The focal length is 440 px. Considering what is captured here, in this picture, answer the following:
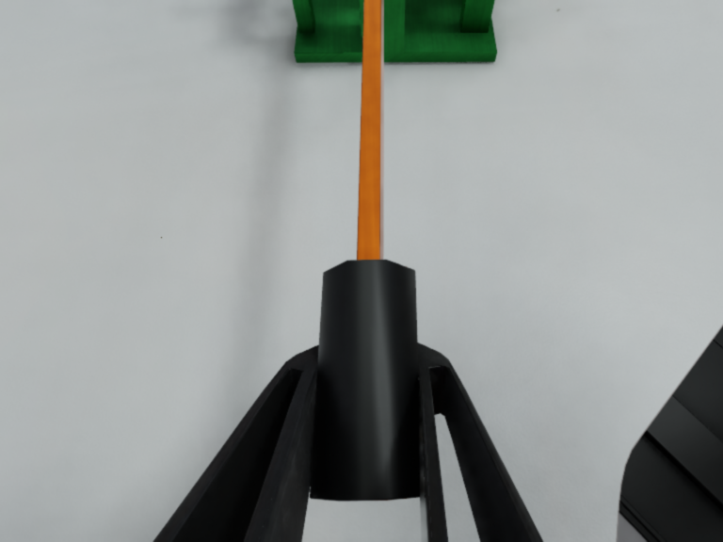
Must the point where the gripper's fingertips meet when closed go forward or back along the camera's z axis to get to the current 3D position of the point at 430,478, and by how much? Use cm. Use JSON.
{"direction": "back", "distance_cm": 4.0}

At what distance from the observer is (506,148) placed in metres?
0.249

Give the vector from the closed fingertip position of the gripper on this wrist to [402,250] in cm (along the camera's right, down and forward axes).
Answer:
(1.9, -3.0, 12.6)

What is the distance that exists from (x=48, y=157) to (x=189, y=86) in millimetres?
88

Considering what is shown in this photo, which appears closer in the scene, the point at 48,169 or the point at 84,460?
the point at 84,460

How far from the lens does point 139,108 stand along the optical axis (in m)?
0.279

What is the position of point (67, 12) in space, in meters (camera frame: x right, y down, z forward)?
(-0.199, -0.177, 0.321)

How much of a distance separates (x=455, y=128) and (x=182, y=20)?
0.204m

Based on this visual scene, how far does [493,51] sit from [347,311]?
25.1 cm

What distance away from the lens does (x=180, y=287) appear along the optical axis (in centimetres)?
22.6

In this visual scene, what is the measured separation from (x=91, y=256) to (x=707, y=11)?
0.421 metres

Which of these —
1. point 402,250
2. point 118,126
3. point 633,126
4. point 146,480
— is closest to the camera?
point 146,480

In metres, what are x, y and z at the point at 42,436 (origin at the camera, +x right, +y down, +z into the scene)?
(-0.134, 0.070, 0.201)

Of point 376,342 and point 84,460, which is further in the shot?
point 84,460

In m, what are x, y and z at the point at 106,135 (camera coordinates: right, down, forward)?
(-0.146, -0.079, 0.271)

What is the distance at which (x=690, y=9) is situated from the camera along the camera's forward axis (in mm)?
289

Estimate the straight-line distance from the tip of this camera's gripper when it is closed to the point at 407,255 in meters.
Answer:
0.129

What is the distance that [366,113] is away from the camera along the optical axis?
4.29 inches

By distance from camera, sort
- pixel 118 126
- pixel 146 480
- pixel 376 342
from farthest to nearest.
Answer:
pixel 118 126 > pixel 146 480 > pixel 376 342

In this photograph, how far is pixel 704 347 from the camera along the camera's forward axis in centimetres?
19.2

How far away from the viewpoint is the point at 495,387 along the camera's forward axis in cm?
19.3

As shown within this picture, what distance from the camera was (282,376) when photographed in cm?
8.6

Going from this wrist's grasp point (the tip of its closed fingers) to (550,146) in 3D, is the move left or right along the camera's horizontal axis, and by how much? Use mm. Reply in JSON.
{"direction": "right", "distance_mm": 108}

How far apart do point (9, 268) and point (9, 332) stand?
35 mm

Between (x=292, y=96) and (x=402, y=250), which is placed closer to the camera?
(x=402, y=250)

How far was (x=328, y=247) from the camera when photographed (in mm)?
229

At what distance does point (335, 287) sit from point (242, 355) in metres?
0.132
